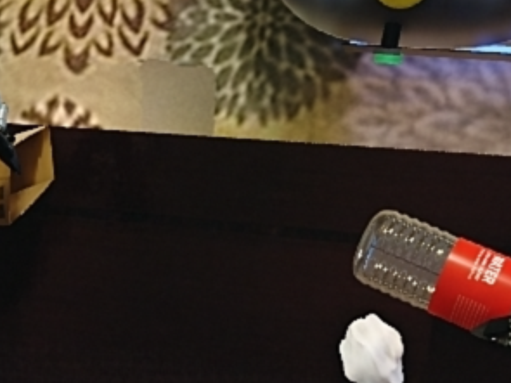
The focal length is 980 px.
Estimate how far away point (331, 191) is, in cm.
81.2
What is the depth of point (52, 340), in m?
0.87
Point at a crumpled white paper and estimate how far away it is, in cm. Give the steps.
Location: (371, 366)
Edges: (341, 353), (401, 353)
Apparent span = 401 - 341 = 60 px
Physical span ≈ 4.6 cm
Depth = focal length * physical span / apparent span = 980 * 4.6 / 60 = 75.1 cm
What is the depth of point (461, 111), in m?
1.60
